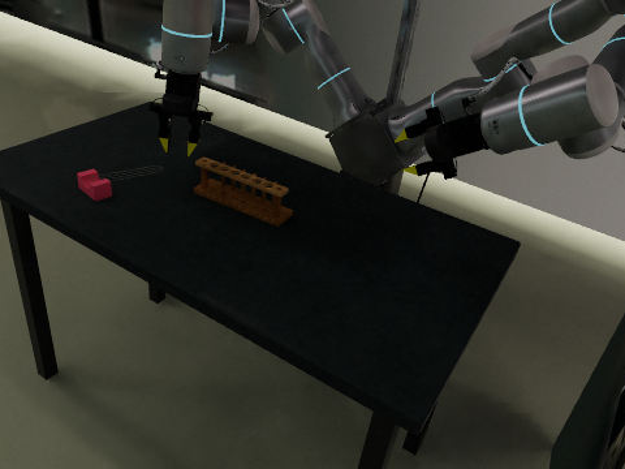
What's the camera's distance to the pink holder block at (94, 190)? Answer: about 1.25 metres
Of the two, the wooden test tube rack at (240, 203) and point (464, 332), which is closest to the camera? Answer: point (464, 332)
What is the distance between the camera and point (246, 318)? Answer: about 1.01 metres
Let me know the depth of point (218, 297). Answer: about 1.04 metres
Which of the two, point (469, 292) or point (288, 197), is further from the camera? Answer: point (288, 197)
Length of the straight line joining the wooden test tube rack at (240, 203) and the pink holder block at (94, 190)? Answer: about 0.33 metres
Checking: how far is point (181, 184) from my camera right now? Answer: about 1.38 metres
